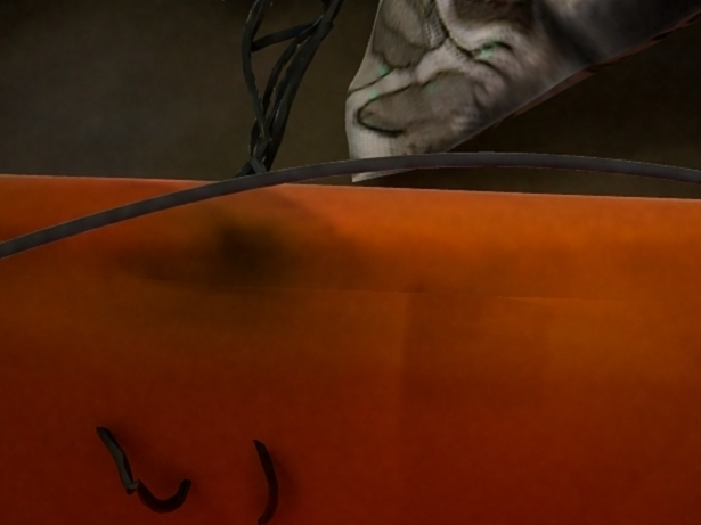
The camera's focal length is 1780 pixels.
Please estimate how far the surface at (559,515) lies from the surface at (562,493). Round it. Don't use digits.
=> one centimetre
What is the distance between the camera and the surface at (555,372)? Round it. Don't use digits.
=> fifty-four centimetres
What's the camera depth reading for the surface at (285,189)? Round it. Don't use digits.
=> fifty-seven centimetres
